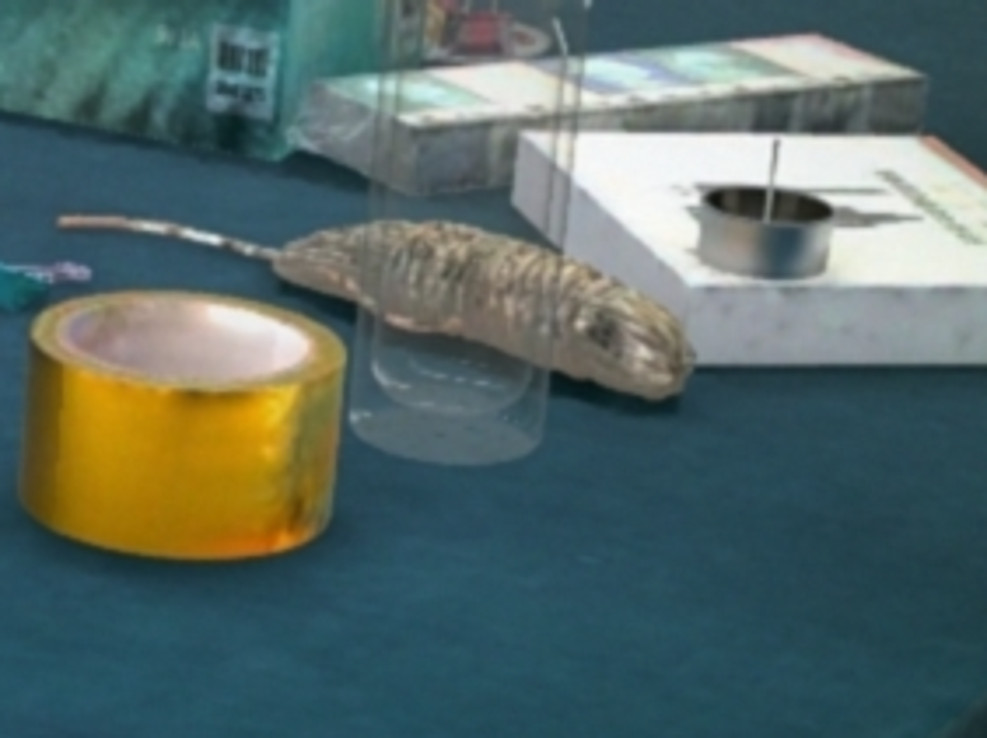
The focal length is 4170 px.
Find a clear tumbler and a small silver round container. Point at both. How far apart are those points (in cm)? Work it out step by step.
Clear tumbler: at (435, 222), depth: about 136.3 cm
Small silver round container: at (796, 243), depth: about 150.9 cm
Gap in the image plane: about 14.0 cm
Depth gap = 150.9 - 136.3 = 14.6 cm
Total distance = sqrt(gap in the image plane^2 + depth gap^2) = sqrt(14.0^2 + 14.6^2) = 20.2 cm
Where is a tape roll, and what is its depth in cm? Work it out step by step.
Pixel: (197, 473)
Edges: (24, 411), (339, 439)
Span in the image = sqrt((339 - 24)^2 + (439 - 411)^2) = 316 px
Actual span: about 9.9 cm
Depth = focal length * actual span / span in the image = 4170 * 9.9 / 316 = 130.6 cm
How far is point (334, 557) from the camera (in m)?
1.304
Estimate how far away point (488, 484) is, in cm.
137.9
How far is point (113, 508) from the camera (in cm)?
129.2
